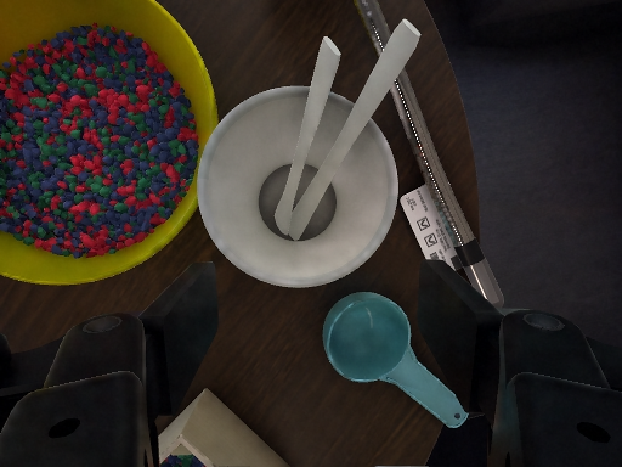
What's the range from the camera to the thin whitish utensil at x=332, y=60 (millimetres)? 130
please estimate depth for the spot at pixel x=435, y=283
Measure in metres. 0.091
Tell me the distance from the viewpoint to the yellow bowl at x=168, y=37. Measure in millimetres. 210
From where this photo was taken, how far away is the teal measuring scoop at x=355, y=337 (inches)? 10.7
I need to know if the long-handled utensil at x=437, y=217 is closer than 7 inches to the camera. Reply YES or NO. NO.
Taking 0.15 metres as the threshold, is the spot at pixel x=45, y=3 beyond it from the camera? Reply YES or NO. YES.
